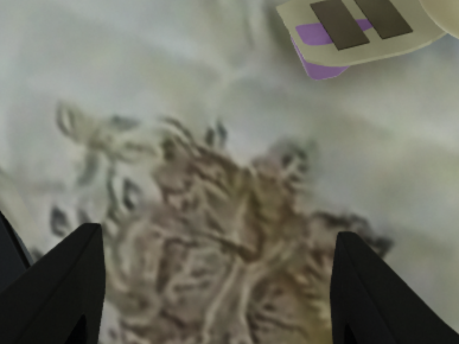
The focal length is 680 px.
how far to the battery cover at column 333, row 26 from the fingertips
4.4 inches
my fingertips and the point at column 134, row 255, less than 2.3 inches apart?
nope
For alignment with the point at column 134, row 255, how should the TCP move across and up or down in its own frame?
1.2 inches left, 2.9 inches down
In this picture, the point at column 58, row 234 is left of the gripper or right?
left
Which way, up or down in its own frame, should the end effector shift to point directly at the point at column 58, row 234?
down
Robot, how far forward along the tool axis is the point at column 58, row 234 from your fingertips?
3.3 inches
